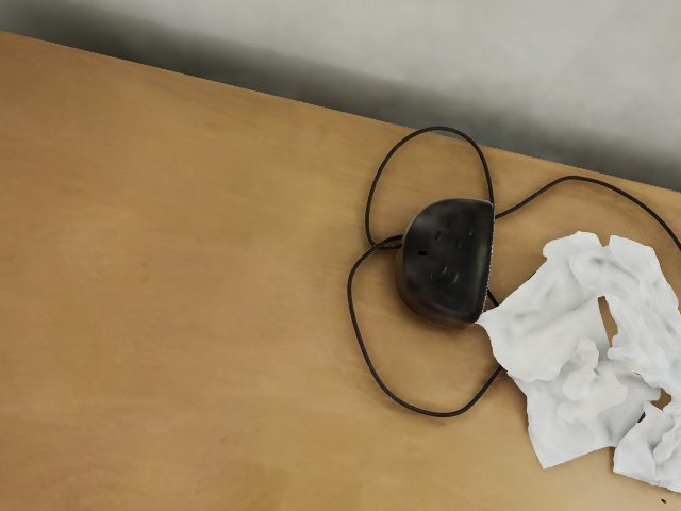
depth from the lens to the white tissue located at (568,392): 45.7 centimetres.
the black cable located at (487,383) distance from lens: 49.9 centimetres.
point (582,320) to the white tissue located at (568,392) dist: 5.3 centimetres.
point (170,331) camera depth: 49.1 centimetres.
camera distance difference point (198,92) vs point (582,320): 8.3 centimetres.
